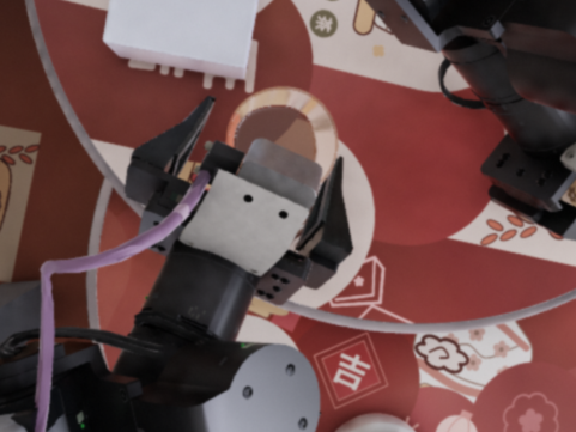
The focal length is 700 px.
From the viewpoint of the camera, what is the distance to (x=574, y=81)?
1.013ft

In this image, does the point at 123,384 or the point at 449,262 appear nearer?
the point at 123,384

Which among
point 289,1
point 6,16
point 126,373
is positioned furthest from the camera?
point 6,16

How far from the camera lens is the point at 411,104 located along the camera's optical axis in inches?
20.46

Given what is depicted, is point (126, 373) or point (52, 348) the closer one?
point (52, 348)

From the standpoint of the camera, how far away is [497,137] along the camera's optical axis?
1.727 feet

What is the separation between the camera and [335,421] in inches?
23.19

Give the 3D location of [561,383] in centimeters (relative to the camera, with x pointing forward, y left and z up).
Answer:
(60.4, -23.5, -14.4)

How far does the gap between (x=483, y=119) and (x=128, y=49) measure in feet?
0.865

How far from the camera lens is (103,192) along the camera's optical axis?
55.8 centimetres

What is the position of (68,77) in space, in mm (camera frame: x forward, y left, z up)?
(501, 155, 99)

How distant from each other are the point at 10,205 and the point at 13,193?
0.016 meters

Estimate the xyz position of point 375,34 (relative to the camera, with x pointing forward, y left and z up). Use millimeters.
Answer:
(514, -65, 136)

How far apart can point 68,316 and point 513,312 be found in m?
0.600

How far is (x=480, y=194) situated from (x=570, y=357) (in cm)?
18.4

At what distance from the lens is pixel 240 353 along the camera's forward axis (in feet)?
1.070

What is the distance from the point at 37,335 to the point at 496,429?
1.319ft

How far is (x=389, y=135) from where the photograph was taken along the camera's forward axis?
520 mm

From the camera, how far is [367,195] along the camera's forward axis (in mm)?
522

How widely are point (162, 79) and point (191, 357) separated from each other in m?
0.234

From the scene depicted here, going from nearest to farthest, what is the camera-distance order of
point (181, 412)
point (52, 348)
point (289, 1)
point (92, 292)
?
point (181, 412), point (52, 348), point (289, 1), point (92, 292)

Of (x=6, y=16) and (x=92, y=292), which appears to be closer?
(x=92, y=292)

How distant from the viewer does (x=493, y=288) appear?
1.752ft
